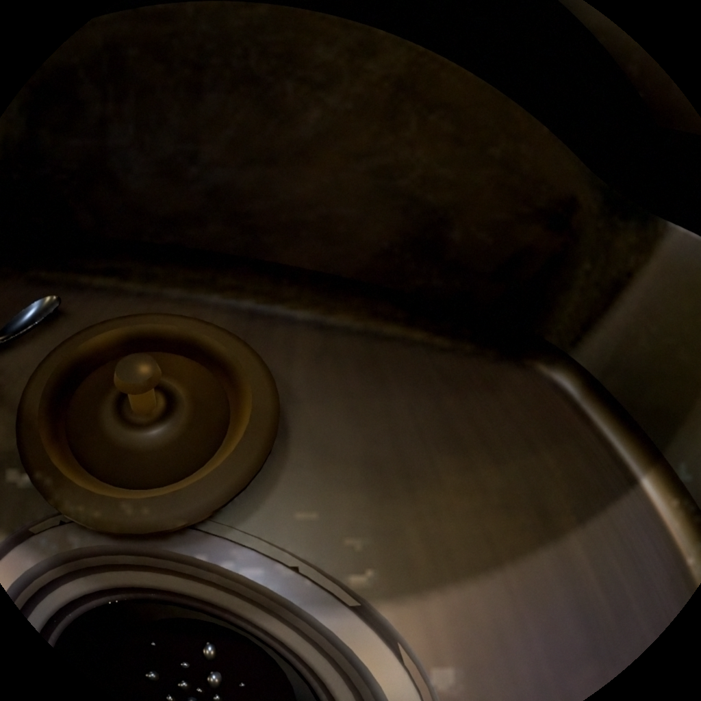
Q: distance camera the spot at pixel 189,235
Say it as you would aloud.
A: Twelve centimetres
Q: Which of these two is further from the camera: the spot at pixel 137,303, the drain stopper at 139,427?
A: The spot at pixel 137,303
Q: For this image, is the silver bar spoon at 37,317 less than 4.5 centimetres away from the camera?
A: No
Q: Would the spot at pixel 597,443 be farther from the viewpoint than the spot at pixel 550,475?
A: Yes
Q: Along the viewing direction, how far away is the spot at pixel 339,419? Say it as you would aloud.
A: Ten centimetres
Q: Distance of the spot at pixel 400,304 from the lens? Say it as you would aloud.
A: Seventeen centimetres
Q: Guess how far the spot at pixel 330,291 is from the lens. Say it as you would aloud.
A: Fifteen centimetres
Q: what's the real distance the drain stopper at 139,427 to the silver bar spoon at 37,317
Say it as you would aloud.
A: Nine centimetres
